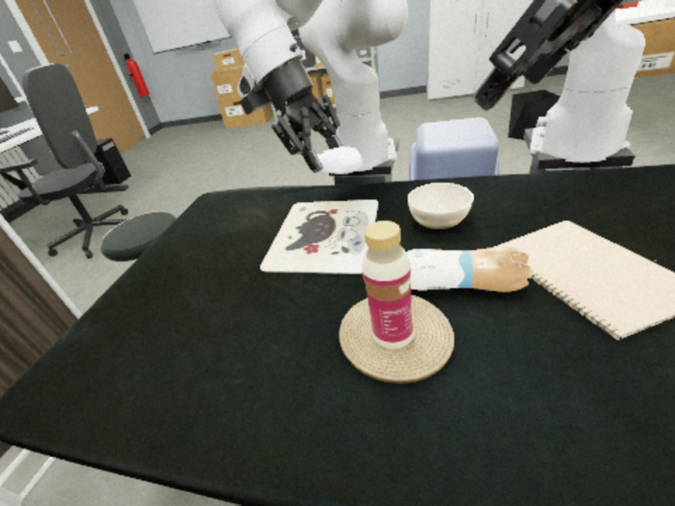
Would you say the white mouse located at column 338, row 159 lies more than 20 cm from where the camera is?
A. Yes
B. No
A
how far away is the round woven coaster located at column 378, row 364 from the camera in this shot
A. 46 cm
B. 27 cm
A
Compute the depth difference, the round bowl located at column 450, row 203 minus the notebook located at column 584, row 257.
A. 60 cm
B. 15 cm
C. 30 cm
B
how far between the white mouse located at column 338, row 159 and the magenta latte bottle located at column 394, row 318
A. 60 cm
B. 28 cm
B
Looking at this photo, what's the depth of pixel column 137, row 267?
A. 229 cm
B. 406 cm
C. 129 cm
D. 73 cm
D
